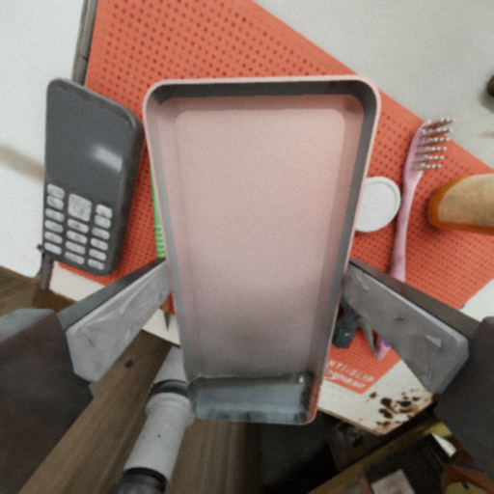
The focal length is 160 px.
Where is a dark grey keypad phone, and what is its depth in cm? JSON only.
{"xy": [77, 122], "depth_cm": 8.3}
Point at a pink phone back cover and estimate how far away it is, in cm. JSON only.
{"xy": [223, 189], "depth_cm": 6.0}
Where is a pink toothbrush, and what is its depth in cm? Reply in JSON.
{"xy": [420, 147], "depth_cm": 8.9}
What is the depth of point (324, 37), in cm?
8.2
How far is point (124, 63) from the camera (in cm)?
8.5
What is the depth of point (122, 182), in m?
0.092
